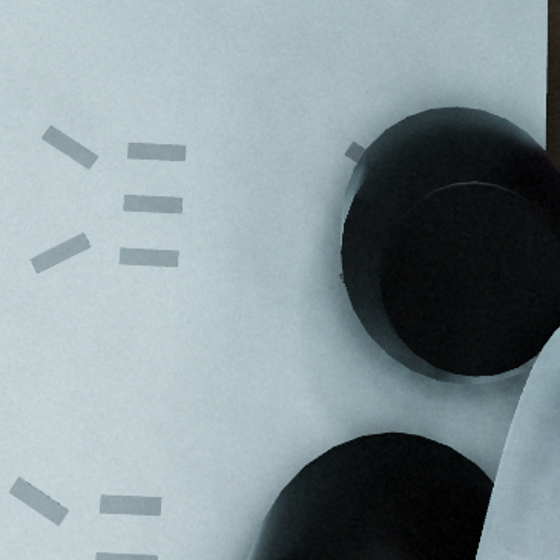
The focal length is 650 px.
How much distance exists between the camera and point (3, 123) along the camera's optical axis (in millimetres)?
79

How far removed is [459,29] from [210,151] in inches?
1.36

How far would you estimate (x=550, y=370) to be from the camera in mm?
49

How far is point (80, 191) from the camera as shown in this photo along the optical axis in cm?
7.9

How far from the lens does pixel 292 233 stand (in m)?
0.08

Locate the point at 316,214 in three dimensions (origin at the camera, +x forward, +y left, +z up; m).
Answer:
(0.079, -0.005, 0.008)

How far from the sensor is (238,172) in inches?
3.10

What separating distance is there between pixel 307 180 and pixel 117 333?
29 mm

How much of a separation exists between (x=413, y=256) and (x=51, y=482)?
50 mm

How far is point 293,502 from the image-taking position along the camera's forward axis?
77 millimetres

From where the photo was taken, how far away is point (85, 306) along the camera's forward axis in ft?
0.26

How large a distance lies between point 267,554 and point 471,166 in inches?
1.76

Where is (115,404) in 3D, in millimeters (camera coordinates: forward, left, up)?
(82, 19, -14)

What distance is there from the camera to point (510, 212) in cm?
6.5
